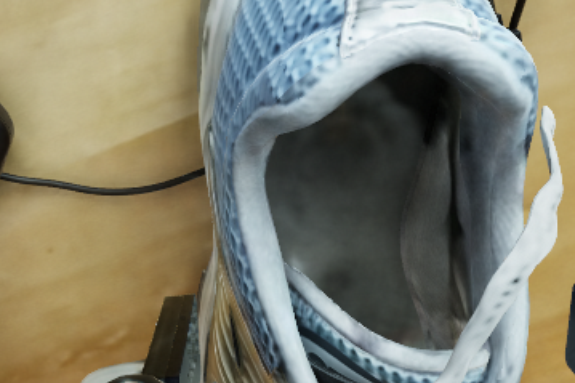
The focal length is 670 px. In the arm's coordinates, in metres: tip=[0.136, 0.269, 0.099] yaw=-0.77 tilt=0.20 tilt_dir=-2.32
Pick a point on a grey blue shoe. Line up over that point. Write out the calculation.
Grey blue shoe: at (396, 71)
Going straight down, the gripper lands at: (338, 191)
Gap right in the image ≈ 0.015 m
Gap up in the image ≈ 0.042 m
Image right, in the arm's axes = (cos(yaw), sin(yaw)) = (cos(-0.77), sin(-0.77)) = (0.718, -0.696)
Image up, in the arm's axes = (-sin(yaw), cos(yaw)) = (0.696, 0.718)
Move = gap right * image right + gap up * image up = 0.015 * (0.718, -0.696) + 0.042 * (0.696, 0.718) = (0.040, 0.020) m
New position = tip + move = (0.136, 0.269) + (0.040, 0.020) = (0.176, 0.289) m
Distance to move = sqrt(0.040^2 + 0.020^2) = 0.045 m
Lined up before moving (within 0.02 m)? 0.045 >= 0.02, so no
